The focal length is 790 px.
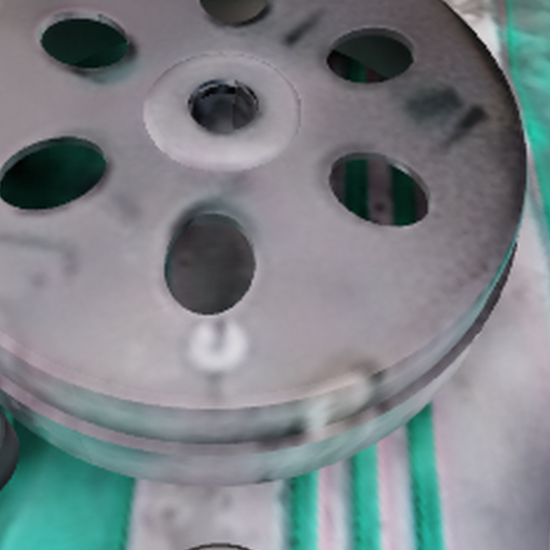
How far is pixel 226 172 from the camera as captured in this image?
15.9cm

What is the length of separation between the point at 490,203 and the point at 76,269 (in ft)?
0.269

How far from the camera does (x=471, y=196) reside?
159 mm

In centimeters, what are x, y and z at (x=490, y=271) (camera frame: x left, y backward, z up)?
(-4.1, -15.1, 0.1)

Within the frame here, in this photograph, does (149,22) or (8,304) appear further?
(149,22)

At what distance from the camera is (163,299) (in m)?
0.144

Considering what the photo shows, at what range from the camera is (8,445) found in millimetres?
157

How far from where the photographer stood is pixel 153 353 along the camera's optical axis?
0.139m

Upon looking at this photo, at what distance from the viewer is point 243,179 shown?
0.158 meters

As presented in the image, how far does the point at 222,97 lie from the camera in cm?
17.5

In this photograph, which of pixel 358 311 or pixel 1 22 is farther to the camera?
pixel 1 22

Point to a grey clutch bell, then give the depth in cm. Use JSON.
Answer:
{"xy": [316, 372], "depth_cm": 13.9}

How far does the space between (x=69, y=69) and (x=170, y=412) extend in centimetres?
8.1

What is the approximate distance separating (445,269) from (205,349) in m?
0.048

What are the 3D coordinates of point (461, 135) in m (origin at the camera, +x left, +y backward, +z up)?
(-0.040, -0.167, 0.030)

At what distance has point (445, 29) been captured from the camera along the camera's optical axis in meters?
0.183
